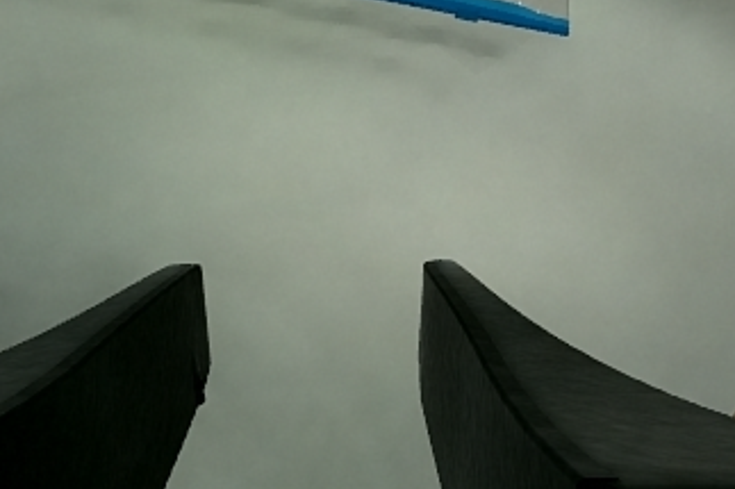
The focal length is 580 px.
What's the forward offset of the spot at pixel column 39, row 217 from the fingertips along the tool axis?
a: 12.7 cm
b: 23.6 cm
a
Along the gripper's pointing direction, how far is the fingertip plane from the spot at pixel column 42, row 103?
a: 6.7 cm
b: 27.9 cm
c: 17.3 cm
d: 10.8 cm
c
Determine the lateral and vertical displacement of the end effector required to align it with the spot at pixel column 42, row 103 in the gripper frame.
a: 13.6 cm left and 0.6 cm up
b: 13.6 cm right and 0.6 cm up
a
How far should the hand move laterally to line up with the spot at pixel column 39, row 217?
a: 12.1 cm left
b: 12.1 cm right
a
